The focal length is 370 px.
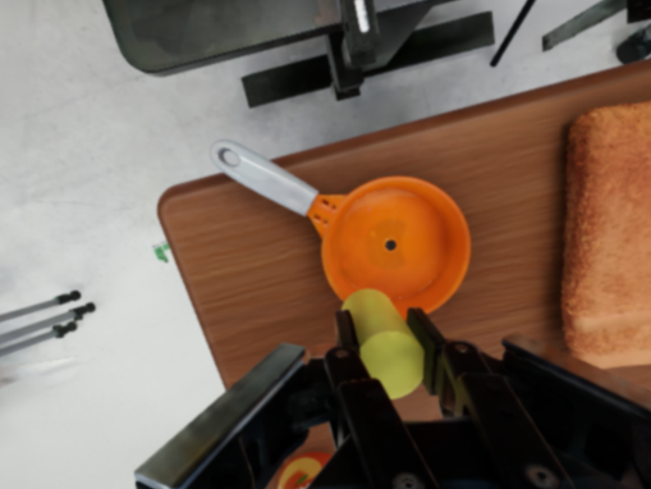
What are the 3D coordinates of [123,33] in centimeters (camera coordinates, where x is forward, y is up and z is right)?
(26.0, 14.4, -13.9)

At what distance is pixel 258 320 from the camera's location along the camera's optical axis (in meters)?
0.262

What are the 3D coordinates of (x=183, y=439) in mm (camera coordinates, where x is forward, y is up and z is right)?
(79, -44, -32)

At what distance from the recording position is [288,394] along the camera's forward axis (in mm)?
111

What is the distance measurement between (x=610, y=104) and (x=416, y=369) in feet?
0.726

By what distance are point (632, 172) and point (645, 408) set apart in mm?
191

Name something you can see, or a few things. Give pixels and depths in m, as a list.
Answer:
- orange toy frying pan [429,241]: 0.244 m

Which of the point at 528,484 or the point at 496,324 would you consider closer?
the point at 528,484

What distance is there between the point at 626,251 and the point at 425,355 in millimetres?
189

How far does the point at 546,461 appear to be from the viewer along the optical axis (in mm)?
70

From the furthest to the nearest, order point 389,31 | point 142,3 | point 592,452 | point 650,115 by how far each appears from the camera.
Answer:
point 389,31, point 142,3, point 650,115, point 592,452

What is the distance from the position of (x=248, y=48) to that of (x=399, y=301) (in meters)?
0.206

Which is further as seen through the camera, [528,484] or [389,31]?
[389,31]

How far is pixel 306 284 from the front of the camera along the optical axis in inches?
10.14

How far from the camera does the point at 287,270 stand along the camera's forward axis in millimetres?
255

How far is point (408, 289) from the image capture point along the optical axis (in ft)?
0.822

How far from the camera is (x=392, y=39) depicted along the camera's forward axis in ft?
2.148

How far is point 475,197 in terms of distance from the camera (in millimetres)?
248
